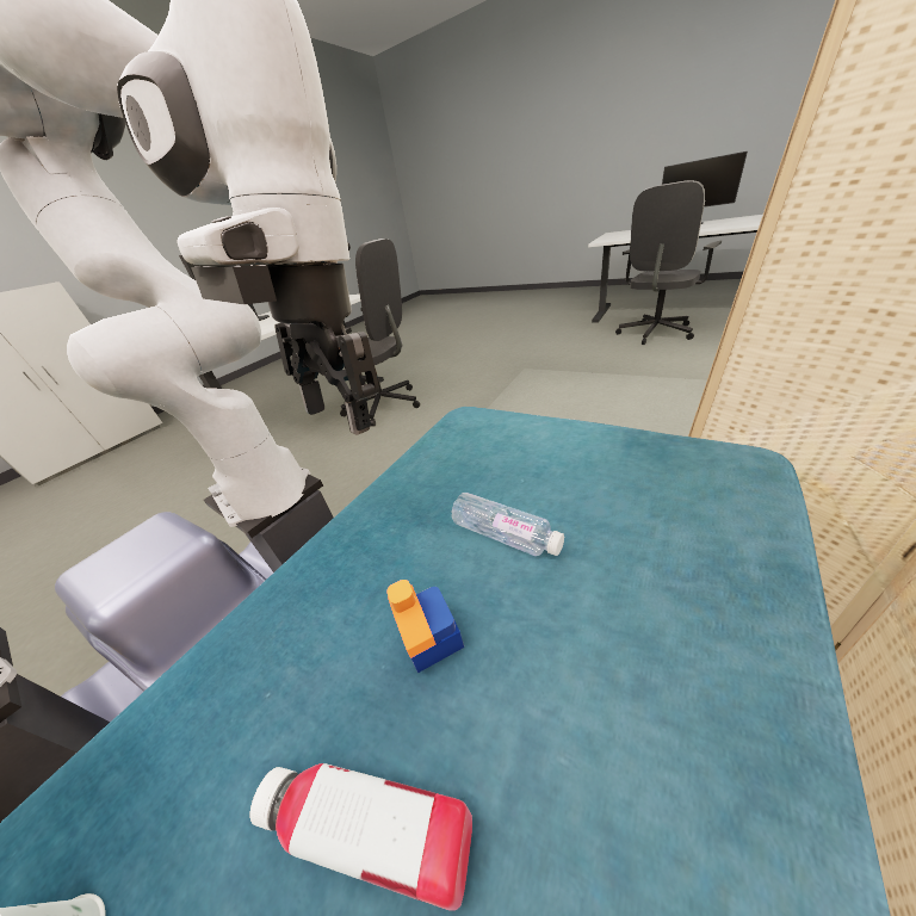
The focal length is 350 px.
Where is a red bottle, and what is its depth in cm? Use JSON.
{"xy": [421, 835], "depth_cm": 27.3}
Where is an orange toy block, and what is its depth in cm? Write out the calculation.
Position in the image: (408, 607)
Endpoints: (395, 583), (423, 650)
Apparent span = sqrt((423 - 395)**2 + (650 - 583)**2) = 73 px
Actual span ~ 8.1 cm
Depth = focal length * actual span / apparent span = 350 * 8.1 / 73 = 38.8 cm
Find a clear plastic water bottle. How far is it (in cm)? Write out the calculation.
Position in the image: (502, 528)
Endpoints: (452, 507), (548, 540)
Apparent span = sqrt((548 - 452)**2 + (540 - 507)**2) = 102 px
Actual span ~ 16.3 cm
Depth = focal length * actual span / apparent span = 350 * 16.3 / 102 = 55.9 cm
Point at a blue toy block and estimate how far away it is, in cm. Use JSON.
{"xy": [444, 642], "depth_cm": 41.7}
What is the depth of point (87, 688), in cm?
84.1
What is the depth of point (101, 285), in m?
0.508
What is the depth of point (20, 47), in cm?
32.3
